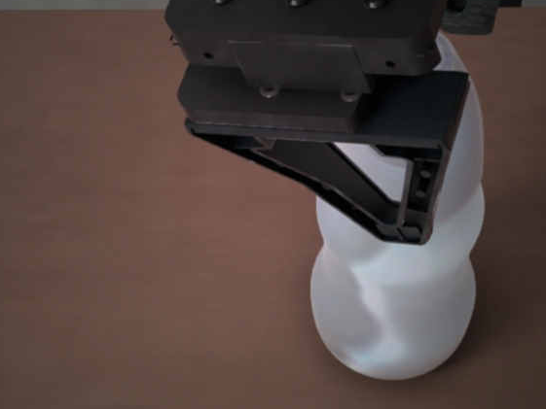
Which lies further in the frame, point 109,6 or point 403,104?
point 109,6

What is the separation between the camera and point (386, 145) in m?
0.428

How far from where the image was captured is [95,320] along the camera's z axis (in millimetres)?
611

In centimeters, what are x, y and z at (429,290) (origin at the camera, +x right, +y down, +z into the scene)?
(4.6, 2.6, 55.2)

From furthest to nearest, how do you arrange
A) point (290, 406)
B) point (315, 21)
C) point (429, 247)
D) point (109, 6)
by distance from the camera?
point (109, 6) → point (290, 406) → point (429, 247) → point (315, 21)

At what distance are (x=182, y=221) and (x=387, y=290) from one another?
10.7 cm

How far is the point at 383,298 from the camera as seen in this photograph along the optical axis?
55.4cm

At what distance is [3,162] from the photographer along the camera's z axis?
0.645 metres

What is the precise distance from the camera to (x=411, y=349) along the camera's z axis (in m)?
0.575

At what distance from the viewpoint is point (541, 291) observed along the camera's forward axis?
2.018 feet

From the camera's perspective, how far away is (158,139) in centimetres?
65.0

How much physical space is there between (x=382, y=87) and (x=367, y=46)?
0.97 inches

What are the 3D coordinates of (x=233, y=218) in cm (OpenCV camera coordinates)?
(-1.4, 0.5, 63.2)

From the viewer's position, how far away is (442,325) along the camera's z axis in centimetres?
57.4

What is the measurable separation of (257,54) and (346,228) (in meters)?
0.118

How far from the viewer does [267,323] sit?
61.0cm

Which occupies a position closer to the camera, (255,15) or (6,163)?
(255,15)

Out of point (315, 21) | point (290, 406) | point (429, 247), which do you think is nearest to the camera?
point (315, 21)

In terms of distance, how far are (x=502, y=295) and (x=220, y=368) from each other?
0.316ft

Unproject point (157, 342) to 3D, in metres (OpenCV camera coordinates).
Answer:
(-0.038, 0.045, 0.607)

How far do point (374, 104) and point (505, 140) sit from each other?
223 millimetres
